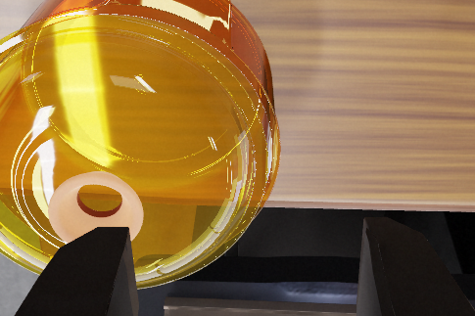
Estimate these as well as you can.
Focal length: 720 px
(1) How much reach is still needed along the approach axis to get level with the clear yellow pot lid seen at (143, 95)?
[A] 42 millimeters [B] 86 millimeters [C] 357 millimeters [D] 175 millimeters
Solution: [A]
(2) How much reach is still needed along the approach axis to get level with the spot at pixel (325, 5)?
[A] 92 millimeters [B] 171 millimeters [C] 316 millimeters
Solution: [A]
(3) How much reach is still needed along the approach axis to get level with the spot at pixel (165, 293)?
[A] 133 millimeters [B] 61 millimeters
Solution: [A]
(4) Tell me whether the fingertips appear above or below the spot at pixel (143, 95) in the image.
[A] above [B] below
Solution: [B]
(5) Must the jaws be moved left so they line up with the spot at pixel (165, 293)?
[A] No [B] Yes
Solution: [B]
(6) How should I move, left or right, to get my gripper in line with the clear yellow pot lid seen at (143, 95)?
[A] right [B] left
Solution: [B]
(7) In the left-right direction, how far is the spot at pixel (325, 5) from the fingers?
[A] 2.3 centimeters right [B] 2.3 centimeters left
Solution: [A]
